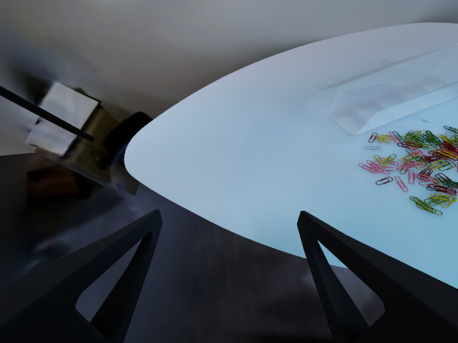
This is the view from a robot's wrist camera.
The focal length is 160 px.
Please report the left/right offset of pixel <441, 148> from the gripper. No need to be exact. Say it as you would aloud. right by thirty-five centimetres
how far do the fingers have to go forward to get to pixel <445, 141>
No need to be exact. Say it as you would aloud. eighteen centimetres
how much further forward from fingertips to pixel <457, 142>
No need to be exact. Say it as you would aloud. seventeen centimetres
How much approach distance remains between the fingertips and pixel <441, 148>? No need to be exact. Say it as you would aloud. seventeen centimetres
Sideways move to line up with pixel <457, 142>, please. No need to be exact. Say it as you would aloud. right by thirty-eight centimetres
